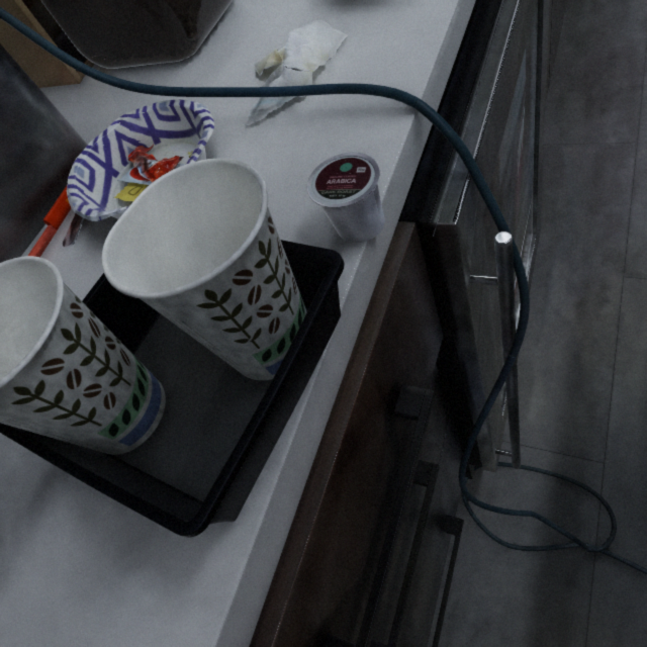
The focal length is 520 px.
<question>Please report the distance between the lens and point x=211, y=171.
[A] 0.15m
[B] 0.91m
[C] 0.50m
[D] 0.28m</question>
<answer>[D]</answer>
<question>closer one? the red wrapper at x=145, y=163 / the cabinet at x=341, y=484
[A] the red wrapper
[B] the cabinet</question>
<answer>[B]</answer>
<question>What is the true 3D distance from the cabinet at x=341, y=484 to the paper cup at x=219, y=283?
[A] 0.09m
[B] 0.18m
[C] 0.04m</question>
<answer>[B]</answer>
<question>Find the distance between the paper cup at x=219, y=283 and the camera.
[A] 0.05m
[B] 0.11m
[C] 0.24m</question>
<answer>[C]</answer>
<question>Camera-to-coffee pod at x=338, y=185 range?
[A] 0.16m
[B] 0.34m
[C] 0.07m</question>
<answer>[B]</answer>
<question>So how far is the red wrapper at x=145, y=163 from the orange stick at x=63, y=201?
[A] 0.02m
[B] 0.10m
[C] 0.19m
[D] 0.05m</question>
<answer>[B]</answer>
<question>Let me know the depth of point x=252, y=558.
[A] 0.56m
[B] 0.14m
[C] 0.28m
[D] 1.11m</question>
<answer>[C]</answer>
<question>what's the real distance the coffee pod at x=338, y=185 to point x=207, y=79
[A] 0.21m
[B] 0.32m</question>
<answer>[B]</answer>
